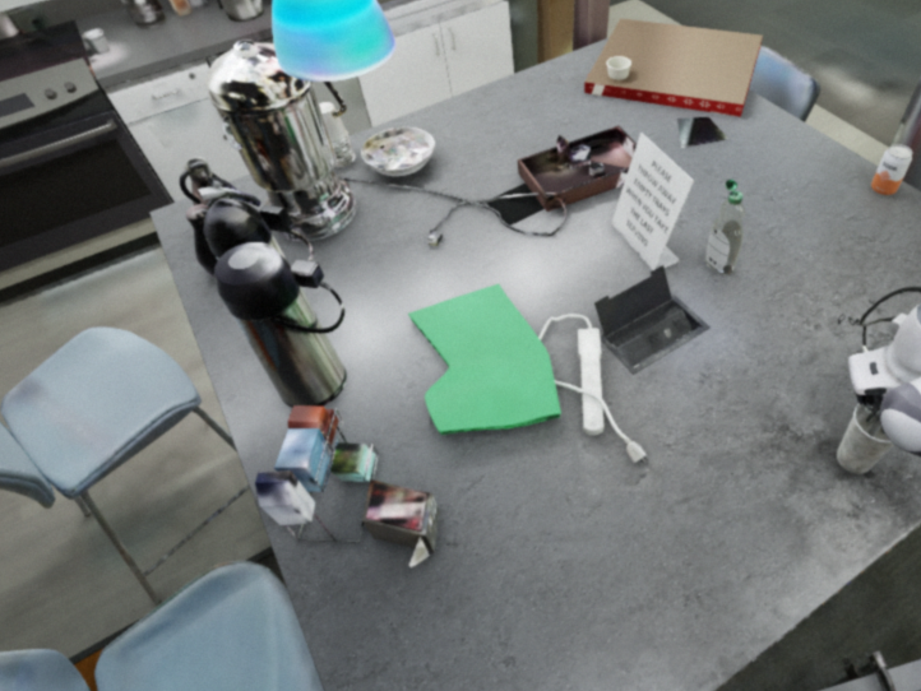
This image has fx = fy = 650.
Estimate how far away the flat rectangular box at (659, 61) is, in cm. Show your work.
Physical span ≈ 50.6 cm
Edge pixels: (600, 53), (752, 76)
Apparent span = sqrt((752 - 600)^2 + (76 - 53)^2) = 154 px
Distance from the camera = focal length * physical span / apparent span = 650 * 50.6 / 154 = 213.6 cm
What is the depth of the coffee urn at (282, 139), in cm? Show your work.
Physical span ≈ 49.2 cm
Edge pixels: (239, 41), (325, 237)
Apparent span = sqrt((325 - 239)^2 + (237 - 41)^2) = 214 px
Distance from the camera = focal length * physical span / apparent span = 650 * 49.2 / 214 = 149.4 cm
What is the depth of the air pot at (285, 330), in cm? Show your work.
Physical span ≈ 18.9 cm
Edge pixels: (249, 344), (336, 292)
Apparent span = sqrt((336 - 249)^2 + (344 - 292)^2) = 101 px
Distance from the camera = focal length * physical span / apparent span = 650 * 18.9 / 101 = 121.6 cm
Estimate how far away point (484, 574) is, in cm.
115.6
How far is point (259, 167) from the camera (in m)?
1.555
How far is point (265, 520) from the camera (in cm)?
123.4
